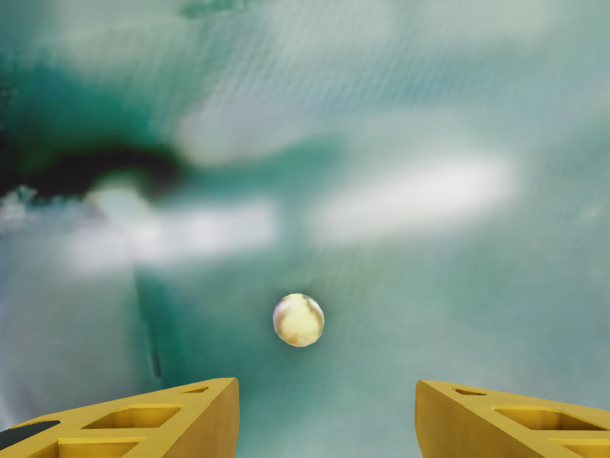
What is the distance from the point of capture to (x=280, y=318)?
102 millimetres

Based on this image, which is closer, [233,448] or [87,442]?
[87,442]

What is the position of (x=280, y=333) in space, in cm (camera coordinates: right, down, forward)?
(-0.9, 3.9, 10.2)

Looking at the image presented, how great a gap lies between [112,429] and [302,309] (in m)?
0.070

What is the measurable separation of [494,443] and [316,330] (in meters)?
0.068

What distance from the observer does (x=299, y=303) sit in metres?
0.104

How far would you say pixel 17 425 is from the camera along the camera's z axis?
0.038m

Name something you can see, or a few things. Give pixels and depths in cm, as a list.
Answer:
- small yellow ball (304,317): 10.0 cm

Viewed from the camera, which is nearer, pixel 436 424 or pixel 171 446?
pixel 171 446

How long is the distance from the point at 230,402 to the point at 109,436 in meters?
0.029

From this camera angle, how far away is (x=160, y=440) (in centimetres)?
3.3

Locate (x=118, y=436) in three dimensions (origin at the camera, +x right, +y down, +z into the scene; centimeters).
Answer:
(-2.4, 2.6, 3.4)

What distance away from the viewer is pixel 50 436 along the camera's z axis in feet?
0.114

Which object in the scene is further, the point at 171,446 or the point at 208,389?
the point at 208,389

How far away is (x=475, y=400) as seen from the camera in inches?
1.93

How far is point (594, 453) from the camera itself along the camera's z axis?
0.033 meters

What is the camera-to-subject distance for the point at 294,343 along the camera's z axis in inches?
3.97

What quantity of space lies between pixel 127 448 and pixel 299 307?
0.072 meters
